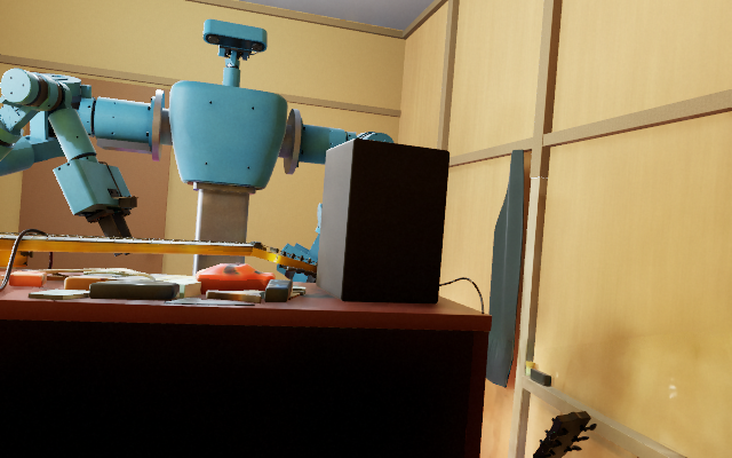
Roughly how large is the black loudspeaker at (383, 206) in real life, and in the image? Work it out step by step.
Physical span: about 24.4 cm
Opposite edges: (376, 302), (389, 142)
Span in pixels = sqrt((389 - 376)^2 + (302 - 142)^2) = 161 px
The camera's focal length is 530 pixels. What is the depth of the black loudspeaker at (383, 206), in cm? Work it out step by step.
Depth = focal length * physical span / span in pixels = 530 * 24.4 / 161 = 80.3 cm
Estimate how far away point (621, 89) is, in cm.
169.9
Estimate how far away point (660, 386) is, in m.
1.47
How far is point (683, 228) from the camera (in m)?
1.44
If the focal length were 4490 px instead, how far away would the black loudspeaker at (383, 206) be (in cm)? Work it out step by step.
Depth = focal length * physical span / span in pixels = 4490 * 24.4 / 161 = 680.5 cm
